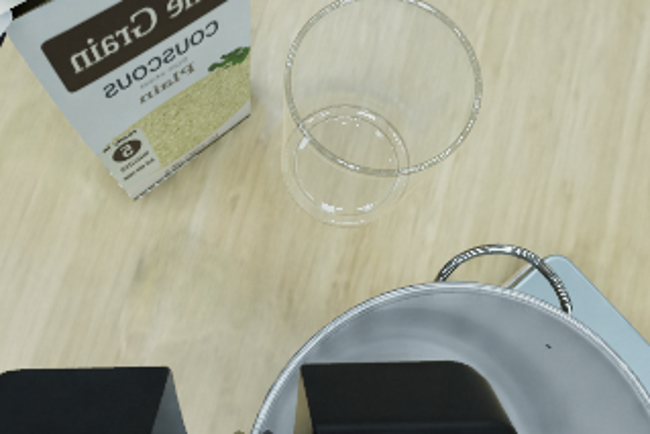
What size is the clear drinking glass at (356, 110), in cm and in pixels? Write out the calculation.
Actual size ≈ 11.3 cm
Opposite edges: (285, 182), (449, 18)
Apparent size = √((449 − 285)² + (182 − 18)²) = 232 px
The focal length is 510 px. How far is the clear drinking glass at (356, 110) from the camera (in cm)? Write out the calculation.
Depth = focal length × actual size ÷ apparent size = 510 × 11.3 ÷ 232 = 24.8 cm
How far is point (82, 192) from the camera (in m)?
0.32
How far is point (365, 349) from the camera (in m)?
0.19
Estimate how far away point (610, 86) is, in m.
0.33
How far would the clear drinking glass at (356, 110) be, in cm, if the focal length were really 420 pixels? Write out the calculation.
Depth = focal length × actual size ÷ apparent size = 420 × 11.3 ÷ 232 = 20.5 cm
